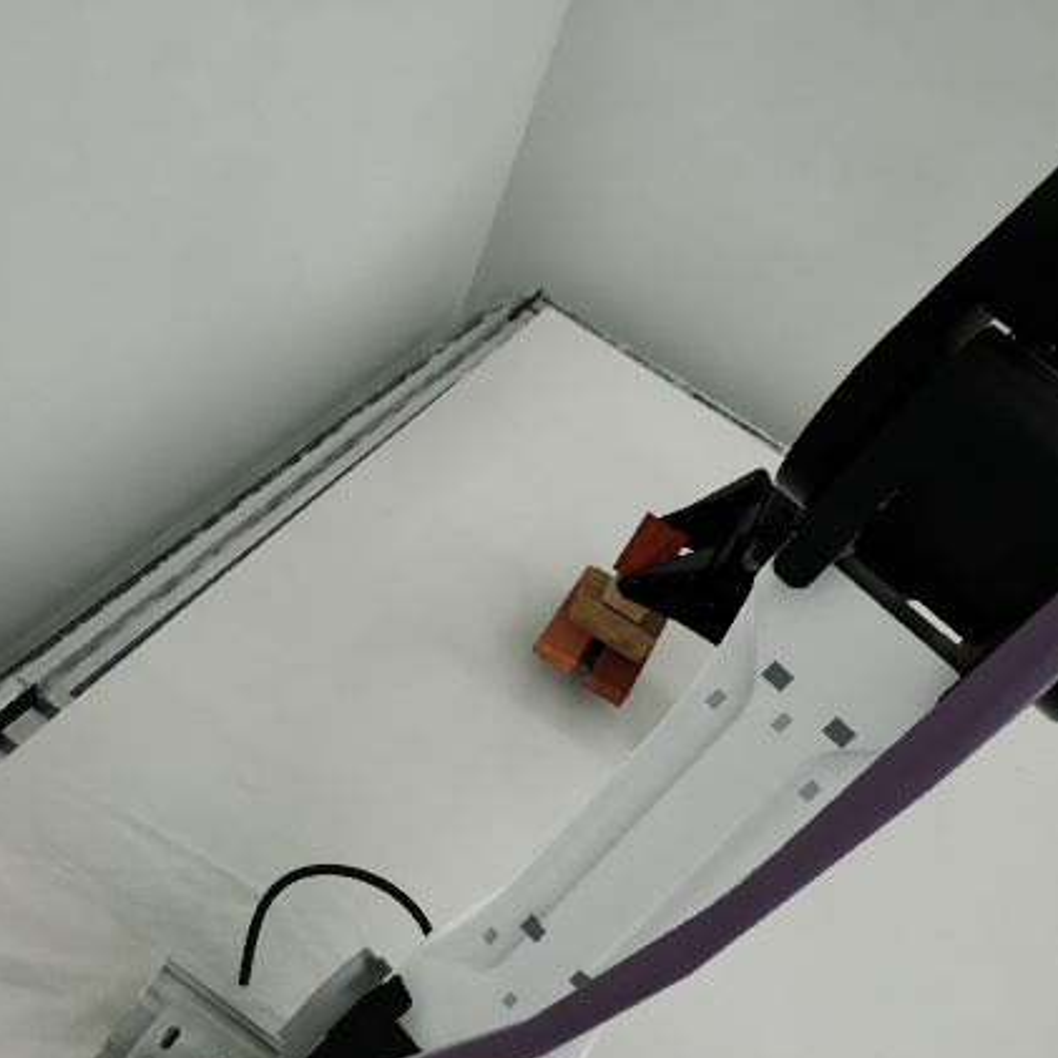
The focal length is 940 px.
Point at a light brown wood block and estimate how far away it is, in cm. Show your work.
Location: (627, 644)
Edge pixels: (581, 592), (656, 640)
Span in pixels = √((656 - 581)² + (640 - 592)²) = 89 px
Real span ≈ 5.8 cm
Depth = focal length · real span / span in pixels = 940 · 5.8 / 89 = 61.3 cm
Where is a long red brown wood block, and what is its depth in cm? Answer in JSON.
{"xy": [604, 679], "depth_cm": 61.4}
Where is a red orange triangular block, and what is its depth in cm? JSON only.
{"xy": [669, 541], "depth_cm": 56.7}
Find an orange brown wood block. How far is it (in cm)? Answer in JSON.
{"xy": [556, 644], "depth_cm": 61.8}
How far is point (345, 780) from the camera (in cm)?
55.7
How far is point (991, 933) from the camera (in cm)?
64.9
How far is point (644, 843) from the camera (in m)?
0.258
